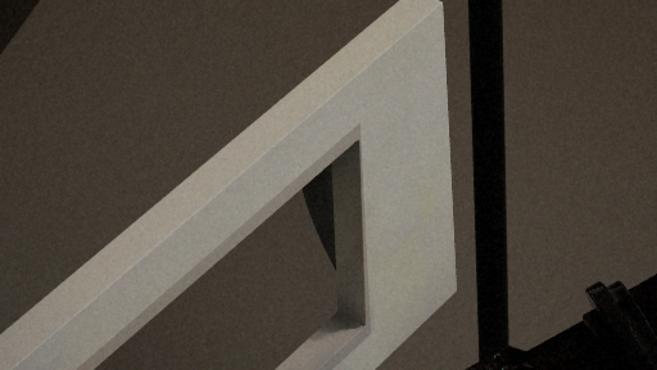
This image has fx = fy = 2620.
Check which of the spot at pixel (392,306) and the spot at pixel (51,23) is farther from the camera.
spot at pixel (51,23)

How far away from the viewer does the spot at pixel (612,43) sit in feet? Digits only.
5.1

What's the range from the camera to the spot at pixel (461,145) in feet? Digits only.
4.9

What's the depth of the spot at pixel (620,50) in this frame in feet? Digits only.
5.1

